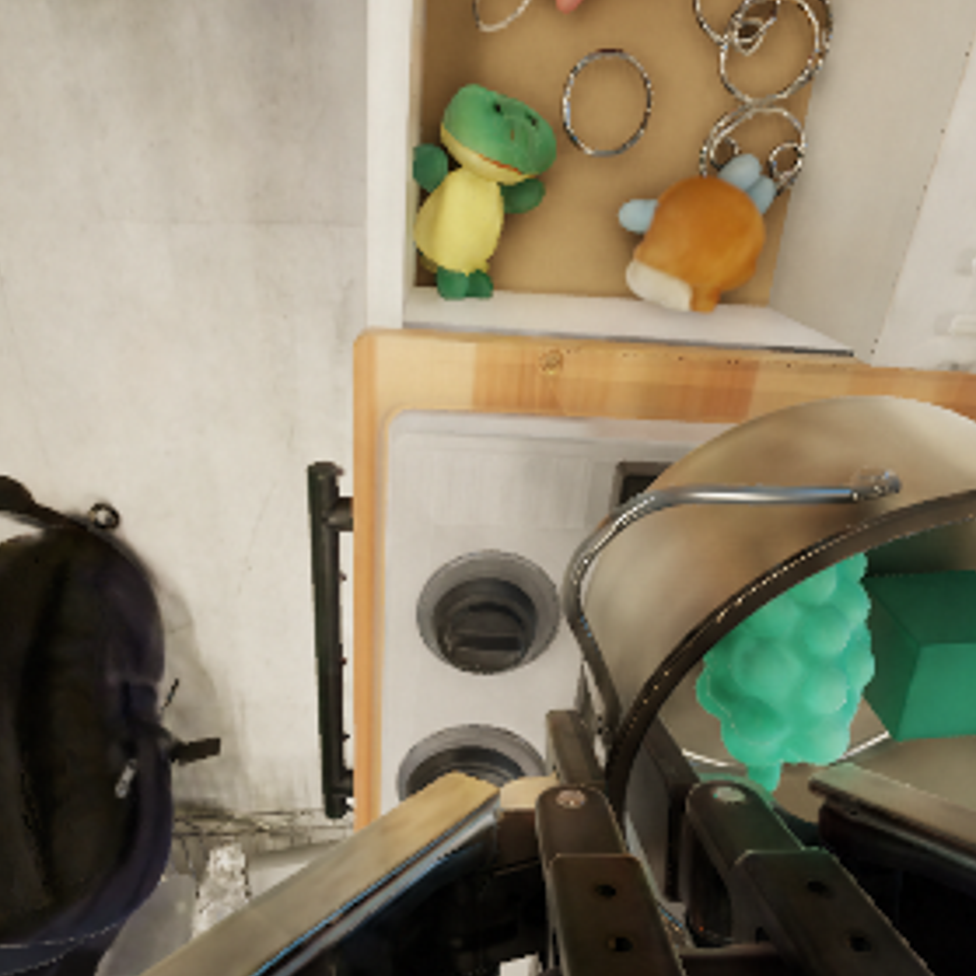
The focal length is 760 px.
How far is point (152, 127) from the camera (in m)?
0.705
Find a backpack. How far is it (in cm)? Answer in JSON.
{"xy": [36, 816], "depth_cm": 72.6}
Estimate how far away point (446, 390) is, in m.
0.242
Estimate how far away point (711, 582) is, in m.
0.138
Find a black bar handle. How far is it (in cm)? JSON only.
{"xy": [327, 596], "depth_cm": 34.3}
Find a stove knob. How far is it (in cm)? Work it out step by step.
Position in the image: (501, 641)
Endpoints: (430, 626), (538, 626)
Span in pixels = 538 - 430 = 108 px
True span ≈ 3.6 cm
Distance = focal length * true span / span in pixels = 760 * 3.6 / 108 = 25.3 cm
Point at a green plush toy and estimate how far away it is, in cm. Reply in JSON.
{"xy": [453, 225], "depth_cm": 27.1}
